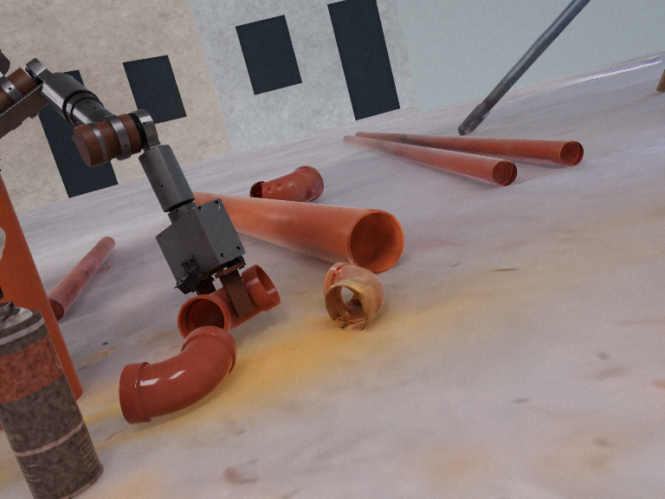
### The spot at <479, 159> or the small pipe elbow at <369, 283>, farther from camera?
spot at <479, 159>

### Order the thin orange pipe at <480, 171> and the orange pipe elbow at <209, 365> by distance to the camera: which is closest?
orange pipe elbow

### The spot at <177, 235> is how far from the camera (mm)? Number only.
809

